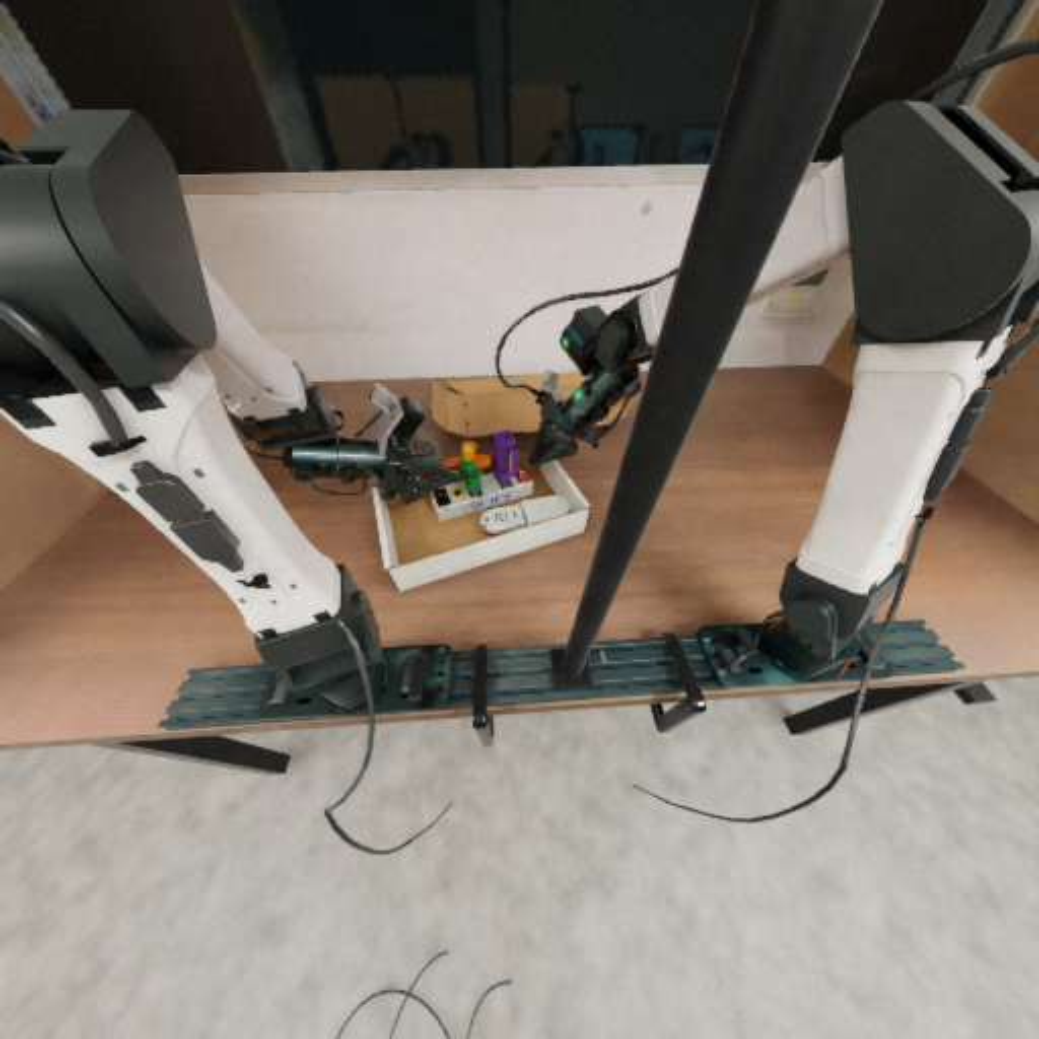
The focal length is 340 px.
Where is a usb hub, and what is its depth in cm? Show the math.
Pixel: (459, 502)
Opposite edges: (434, 506), (529, 477)
Apparent size = sqrt((529 - 434)^2 + (506 - 477)^2) = 99 px
Real size ≈ 16.8 cm
Depth = focal length * real size / apparent size = 340 * 16.8 / 99 = 57.7 cm
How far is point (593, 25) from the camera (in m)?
0.55
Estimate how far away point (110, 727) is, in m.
0.38
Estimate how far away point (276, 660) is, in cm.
28.3
